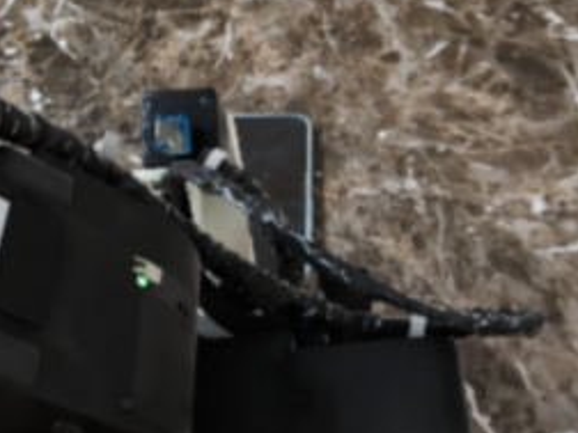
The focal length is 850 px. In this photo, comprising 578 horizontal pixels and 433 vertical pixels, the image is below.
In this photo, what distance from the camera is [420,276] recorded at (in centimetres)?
49.1

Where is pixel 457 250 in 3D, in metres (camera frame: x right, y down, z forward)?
(0.101, 0.021, 0.503)

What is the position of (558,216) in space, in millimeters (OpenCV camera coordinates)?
(166, 0, 517)

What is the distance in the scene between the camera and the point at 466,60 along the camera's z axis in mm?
628

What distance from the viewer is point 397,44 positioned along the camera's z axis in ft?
2.121

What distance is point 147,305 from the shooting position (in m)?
0.205

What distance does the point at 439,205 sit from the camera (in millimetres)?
529

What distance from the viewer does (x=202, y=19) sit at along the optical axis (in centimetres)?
68.3

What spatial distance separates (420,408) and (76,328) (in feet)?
0.317

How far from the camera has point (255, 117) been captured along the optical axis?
1.909ft

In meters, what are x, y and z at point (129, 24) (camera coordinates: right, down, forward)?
(-0.124, -0.151, 0.684)

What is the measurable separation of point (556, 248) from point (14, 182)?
37.5 cm

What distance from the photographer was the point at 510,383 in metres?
0.437

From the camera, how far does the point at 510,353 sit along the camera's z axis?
450mm

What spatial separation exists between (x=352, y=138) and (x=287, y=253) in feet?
0.944
